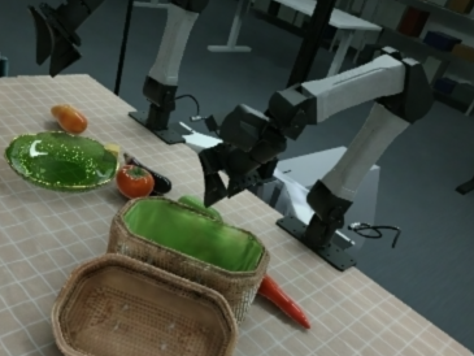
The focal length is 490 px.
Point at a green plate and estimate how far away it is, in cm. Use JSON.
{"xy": [57, 170], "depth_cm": 111.4}
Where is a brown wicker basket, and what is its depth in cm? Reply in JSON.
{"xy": [151, 267], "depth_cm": 76.2}
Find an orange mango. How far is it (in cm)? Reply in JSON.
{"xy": [72, 124], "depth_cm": 124.6}
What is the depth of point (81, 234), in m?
0.957
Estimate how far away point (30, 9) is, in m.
1.039
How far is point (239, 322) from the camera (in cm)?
84.7
